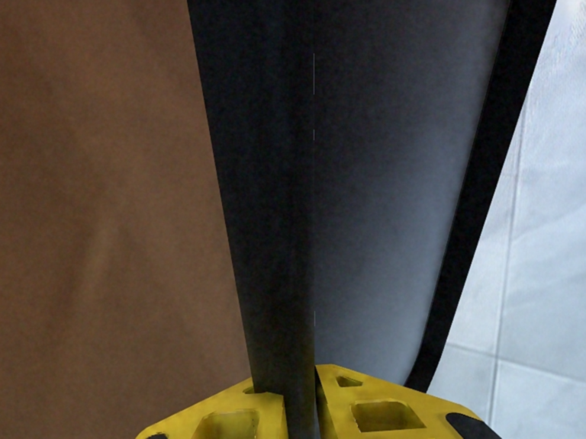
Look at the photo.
Q: I need to know if the spot at (151, 217) is closer than 16 cm to the camera.
A: yes
Q: Quick one: the spot at (183, 225) or the spot at (117, 326), which is farther out from the camera?
A: spot at (183, 225)
Q: Determine the distance from the spot at (399, 104) to the spot at (183, 225). (Unit: cm) Leave out the unit.
A: 9.2
